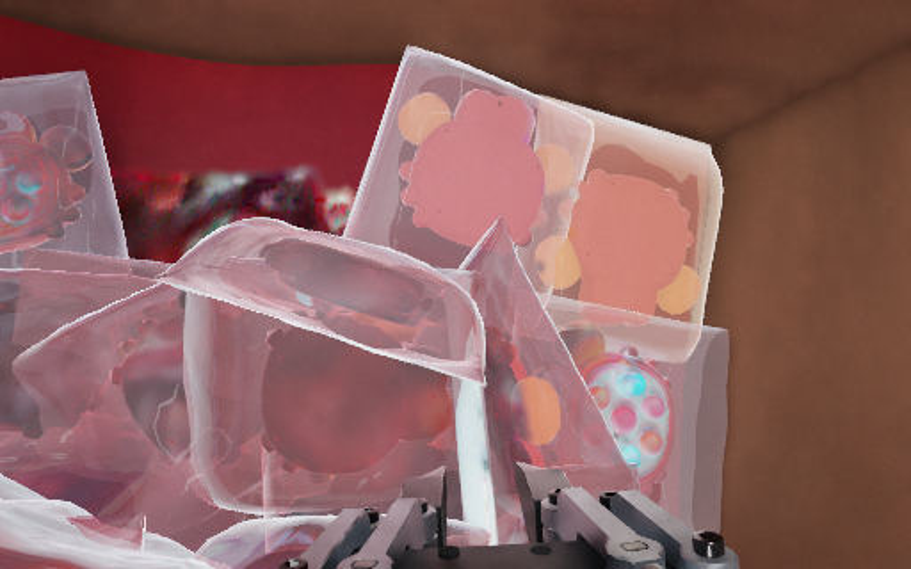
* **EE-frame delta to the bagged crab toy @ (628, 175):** Right: 0.098 metres, then up: 0.137 metres, then forward: 0.149 metres.
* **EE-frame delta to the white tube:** Left: 0.003 metres, then up: 0.002 metres, then forward: 0.072 metres.
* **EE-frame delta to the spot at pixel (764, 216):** Right: 0.183 metres, then up: 0.112 metres, then forward: 0.151 metres.
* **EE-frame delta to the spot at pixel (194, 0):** Left: 0.169 metres, then up: 0.244 metres, then forward: 0.149 metres.
